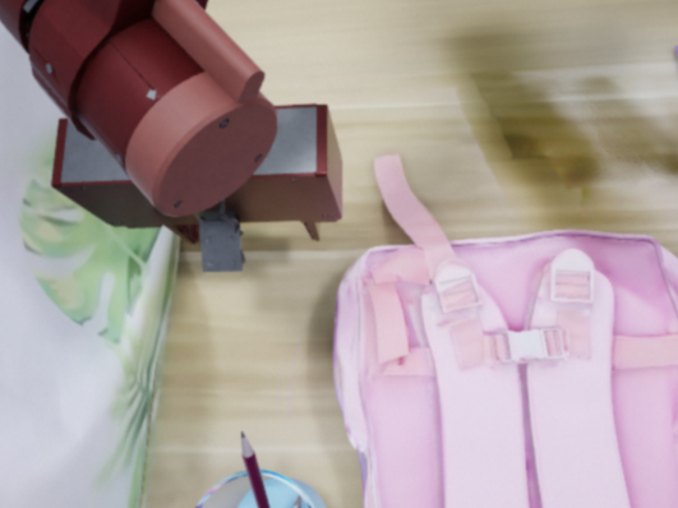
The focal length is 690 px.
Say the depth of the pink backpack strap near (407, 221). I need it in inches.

23.0 inches.

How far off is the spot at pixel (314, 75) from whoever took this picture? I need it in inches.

26.1 inches.

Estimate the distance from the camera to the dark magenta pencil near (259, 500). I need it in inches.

18.4 inches.

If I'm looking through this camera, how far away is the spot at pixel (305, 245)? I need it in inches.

24.1 inches.

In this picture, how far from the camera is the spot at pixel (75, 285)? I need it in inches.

20.6 inches.

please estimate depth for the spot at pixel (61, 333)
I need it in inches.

17.5 inches.

